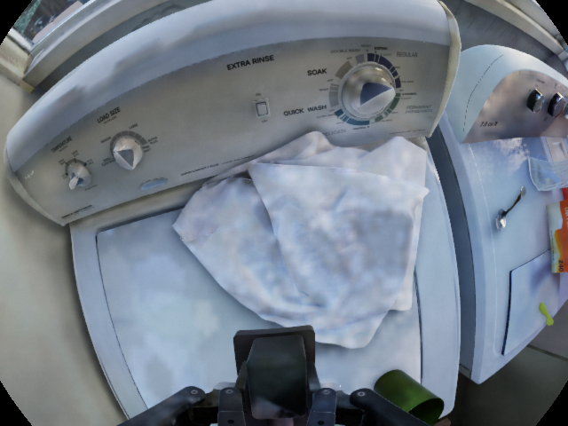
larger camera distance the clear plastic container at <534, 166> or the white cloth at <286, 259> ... The clear plastic container.
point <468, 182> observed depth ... 303 millimetres.
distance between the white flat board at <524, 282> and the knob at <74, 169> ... 813 millimetres.
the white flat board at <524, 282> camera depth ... 268 millimetres.
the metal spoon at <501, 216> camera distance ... 292 millimetres.
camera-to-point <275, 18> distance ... 157 millimetres.
